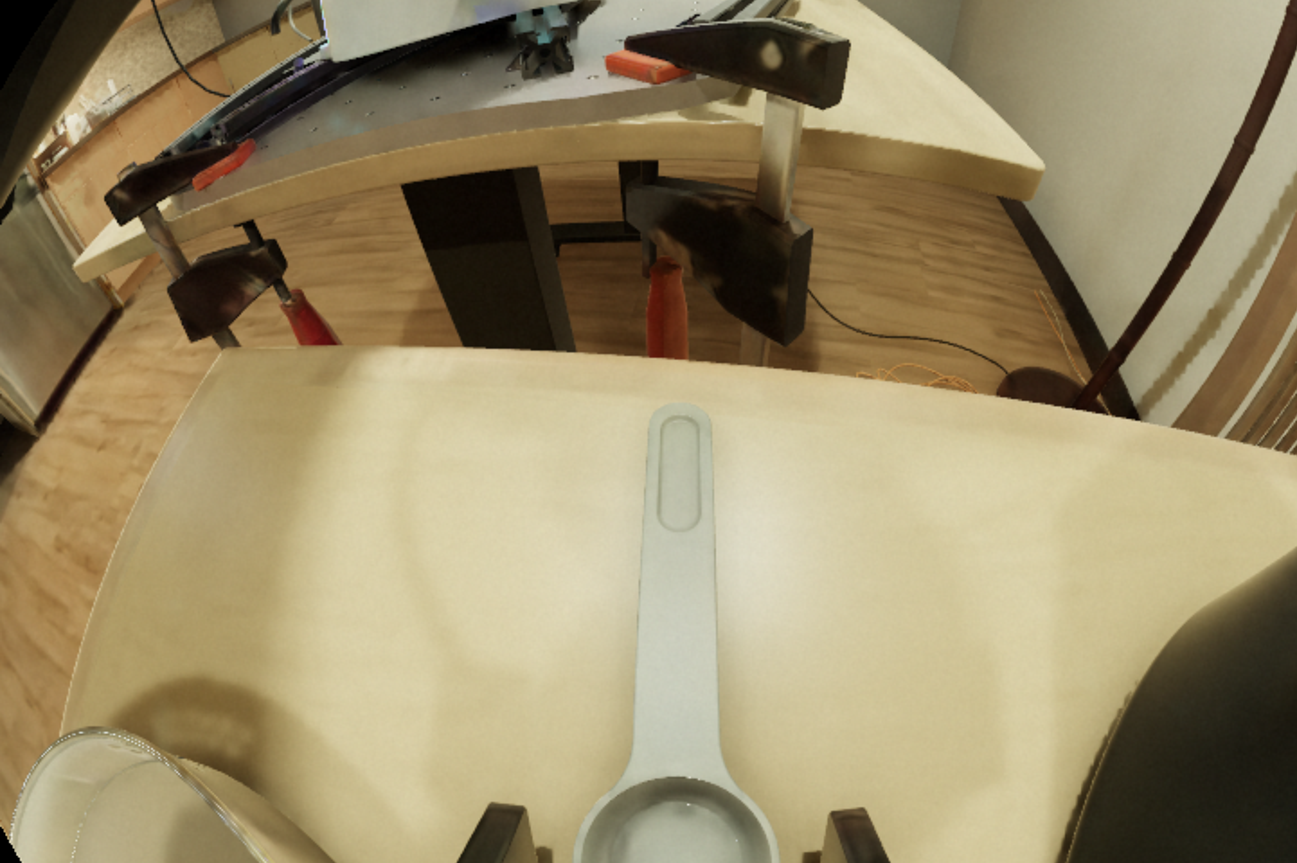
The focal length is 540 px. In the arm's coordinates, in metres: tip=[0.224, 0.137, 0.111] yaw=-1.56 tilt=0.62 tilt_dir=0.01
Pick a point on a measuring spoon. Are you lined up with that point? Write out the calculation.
Measuring spoon: at (716, 856)
Where the gripper would land if lowered vertically: (678, 828)
Error right in the image ~ 0.009 m
Error up in the image ~ -0.007 m
Image right, in the arm's axes = (cos(yaw), sin(yaw)) = (cos(-1.56), sin(-1.56)) = (0.011, -1.000)
Image up, in the arm's axes = (-sin(yaw), cos(yaw)) = (1.000, 0.011)
Move = error right * image right + error up * image up = 0.009 * (0.011, -1.000) + (-0.007) * (1.000, 0.011) = (-0.007, -0.009) m
New position = tip + move = (0.224, 0.137) + (-0.007, -0.009) = (0.217, 0.128) m
Length of the move = sqrt((-0.007)**2 + (-0.009)**2) = 0.011 m
Lined up (within 0.02 m)? 0.011 < 0.02, so yes
